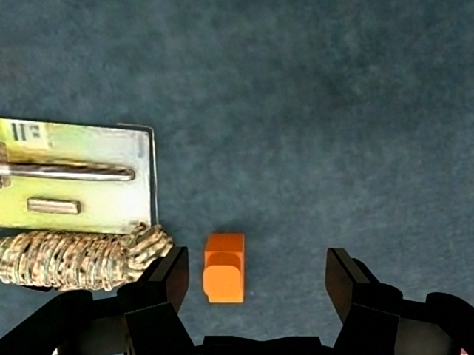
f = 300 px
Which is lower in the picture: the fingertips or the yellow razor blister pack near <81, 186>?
the fingertips
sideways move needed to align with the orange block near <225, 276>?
left by 2.3 centimetres
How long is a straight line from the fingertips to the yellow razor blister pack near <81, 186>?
approximately 19.0 centimetres
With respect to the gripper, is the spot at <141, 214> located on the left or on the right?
left
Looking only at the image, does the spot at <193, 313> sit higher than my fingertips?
no
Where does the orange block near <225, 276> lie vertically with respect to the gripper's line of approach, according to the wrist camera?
down by 4.5 centimetres
